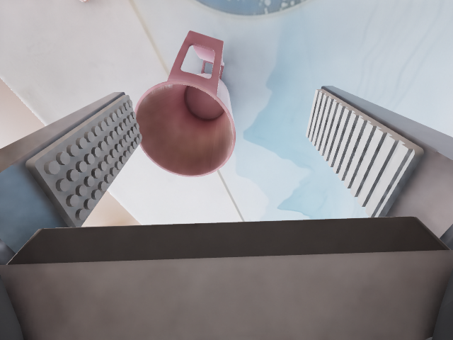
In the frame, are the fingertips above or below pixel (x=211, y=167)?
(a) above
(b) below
a
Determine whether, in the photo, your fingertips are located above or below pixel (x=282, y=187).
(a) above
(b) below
a
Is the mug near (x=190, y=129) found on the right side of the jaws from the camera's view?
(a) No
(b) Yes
a
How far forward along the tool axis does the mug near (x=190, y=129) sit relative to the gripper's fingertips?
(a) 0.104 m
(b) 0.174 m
a
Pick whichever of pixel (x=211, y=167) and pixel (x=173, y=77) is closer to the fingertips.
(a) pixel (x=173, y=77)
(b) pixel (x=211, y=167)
a
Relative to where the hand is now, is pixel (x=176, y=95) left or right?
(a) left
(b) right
a
